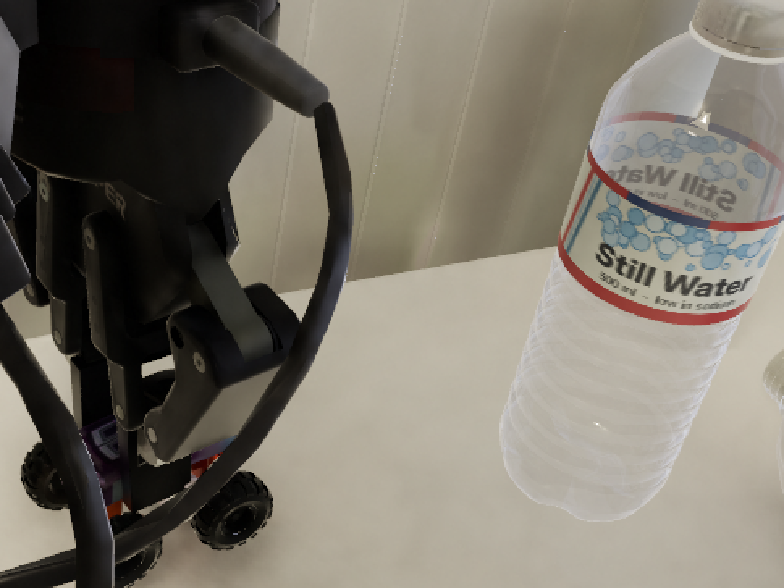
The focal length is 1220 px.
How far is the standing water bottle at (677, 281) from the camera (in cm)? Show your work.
Physical size ≈ 6.2 cm
Edge pixels: (557, 236), (746, 308)
Size in pixels = √((746 - 557)² + (308 - 236)²) = 202 px
Depth = focal length × physical size / size in pixels = 1220 × 6.2 / 202 = 37.4 cm
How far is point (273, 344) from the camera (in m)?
0.29
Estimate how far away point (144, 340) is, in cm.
32.6
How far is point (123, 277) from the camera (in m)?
0.31
